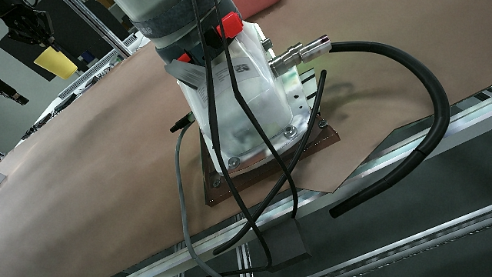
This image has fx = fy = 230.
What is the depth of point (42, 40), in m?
0.66
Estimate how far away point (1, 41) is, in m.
1.55
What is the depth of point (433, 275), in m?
0.68
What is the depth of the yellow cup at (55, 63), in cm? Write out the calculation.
Real span ≈ 6.5 cm
Edge pixels: (51, 72), (62, 53)
Span in the image = √((62 - 51)² + (72 - 53)²) = 22 px
Depth = focal length · real span / span in the image = 230 · 6.5 / 22 = 68.0 cm
